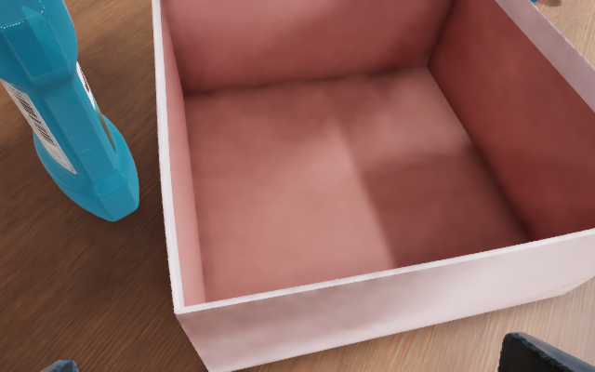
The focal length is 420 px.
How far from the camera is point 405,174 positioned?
261 mm

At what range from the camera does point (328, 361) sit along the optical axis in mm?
198

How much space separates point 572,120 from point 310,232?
14.2 cm

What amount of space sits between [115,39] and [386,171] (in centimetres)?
23.3

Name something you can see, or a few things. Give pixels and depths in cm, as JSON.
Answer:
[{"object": "teal mouthwash bottle", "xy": [94, 165], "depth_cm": 19.6}]

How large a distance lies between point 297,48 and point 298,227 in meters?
0.12

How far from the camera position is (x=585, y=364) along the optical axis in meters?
0.07

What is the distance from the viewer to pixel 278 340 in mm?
163

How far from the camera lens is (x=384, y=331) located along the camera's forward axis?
0.20 metres

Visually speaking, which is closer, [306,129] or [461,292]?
[461,292]

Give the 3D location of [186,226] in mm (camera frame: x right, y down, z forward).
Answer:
(-48, 17, 178)

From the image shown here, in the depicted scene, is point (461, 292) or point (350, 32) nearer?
point (461, 292)

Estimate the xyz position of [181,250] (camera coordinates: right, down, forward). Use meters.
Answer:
(-0.041, 0.023, 0.148)

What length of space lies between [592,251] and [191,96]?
0.24 m

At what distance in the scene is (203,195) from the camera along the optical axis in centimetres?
24.3

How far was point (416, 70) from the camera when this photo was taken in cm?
31.9

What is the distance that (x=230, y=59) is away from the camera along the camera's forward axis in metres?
0.28

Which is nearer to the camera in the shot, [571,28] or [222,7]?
[222,7]
